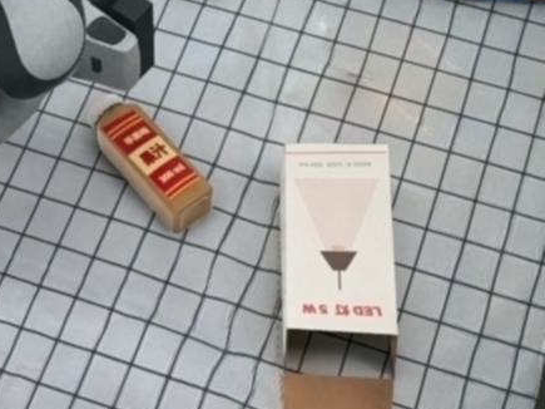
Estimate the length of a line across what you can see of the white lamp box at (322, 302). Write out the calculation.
Real span ≈ 10.4 cm
Opposite edges: (281, 303), (395, 301)
Span in pixels = sqrt((395 - 281)^2 + (303 - 301)^2) = 114 px
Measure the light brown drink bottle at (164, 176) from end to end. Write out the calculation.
Real span ≈ 14.4 cm
Opposite edges: (107, 111), (200, 218)
Span in pixels = sqrt((200 - 107)^2 + (218 - 111)^2) = 142 px
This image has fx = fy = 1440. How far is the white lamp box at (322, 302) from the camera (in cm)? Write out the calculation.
Depth = focal length * real span / span in pixels = 1440 * 10.4 / 114 = 131.4 cm
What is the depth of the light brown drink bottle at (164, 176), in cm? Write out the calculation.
Depth = focal length * real span / span in pixels = 1440 * 14.4 / 142 = 146.0 cm
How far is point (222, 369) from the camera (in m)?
1.36
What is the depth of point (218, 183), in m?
1.47
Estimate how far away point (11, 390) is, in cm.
136.1
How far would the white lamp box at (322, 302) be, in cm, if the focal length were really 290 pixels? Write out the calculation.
Depth = focal length * real span / span in pixels = 290 * 10.4 / 114 = 26.5 cm
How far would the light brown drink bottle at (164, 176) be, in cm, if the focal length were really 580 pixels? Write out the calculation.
Depth = focal length * real span / span in pixels = 580 * 14.4 / 142 = 58.8 cm
